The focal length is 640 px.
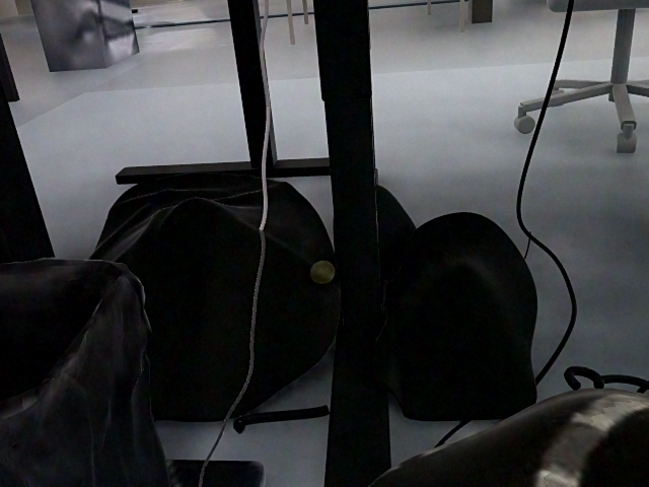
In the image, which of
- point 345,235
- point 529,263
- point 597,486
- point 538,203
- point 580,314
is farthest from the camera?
point 538,203

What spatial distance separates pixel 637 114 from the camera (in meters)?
2.208

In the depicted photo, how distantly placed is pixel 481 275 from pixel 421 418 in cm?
23.3

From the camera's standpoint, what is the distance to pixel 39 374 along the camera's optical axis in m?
0.667

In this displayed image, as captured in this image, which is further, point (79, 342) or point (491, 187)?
point (491, 187)

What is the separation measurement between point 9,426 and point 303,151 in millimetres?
1780

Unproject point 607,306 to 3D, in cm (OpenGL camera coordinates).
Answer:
(51.6, -11.5, -115.8)

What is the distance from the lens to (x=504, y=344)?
0.944 metres

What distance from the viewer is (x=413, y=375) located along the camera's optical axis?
3.112 feet

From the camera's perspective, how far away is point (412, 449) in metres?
0.883

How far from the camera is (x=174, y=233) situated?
93.5 centimetres

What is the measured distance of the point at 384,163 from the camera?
6.455ft

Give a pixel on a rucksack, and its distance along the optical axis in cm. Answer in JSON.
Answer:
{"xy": [443, 301], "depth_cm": 95.7}

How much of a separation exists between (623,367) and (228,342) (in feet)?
2.026

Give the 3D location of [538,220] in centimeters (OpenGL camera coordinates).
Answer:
(50.9, 5.4, -150.9)

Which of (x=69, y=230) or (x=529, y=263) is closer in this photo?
(x=529, y=263)

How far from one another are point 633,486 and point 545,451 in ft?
0.256

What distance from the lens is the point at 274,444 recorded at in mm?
915
